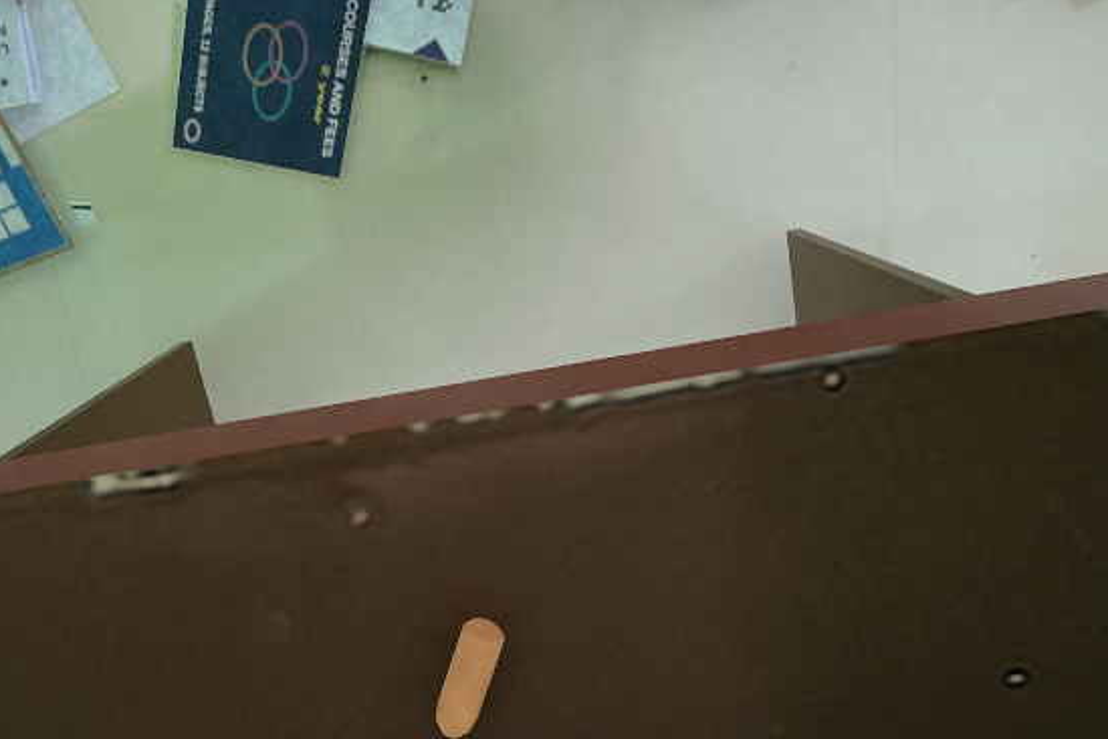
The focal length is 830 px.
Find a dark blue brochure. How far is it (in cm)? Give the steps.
Pixel: (301, 39)
Edges: (183, 42), (357, 73)
Size in pixels = √((357 − 183)² + (73 − 42)²) = 177 px
Actual size ≈ 24.1 cm
Depth = focal length × actual size / size in pixels = 830 × 24.1 / 177 = 113.0 cm
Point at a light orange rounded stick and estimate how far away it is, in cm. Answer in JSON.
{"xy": [477, 637], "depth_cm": 12.5}
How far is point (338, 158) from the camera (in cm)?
114.4
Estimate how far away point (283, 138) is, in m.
1.143
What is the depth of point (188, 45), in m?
1.122
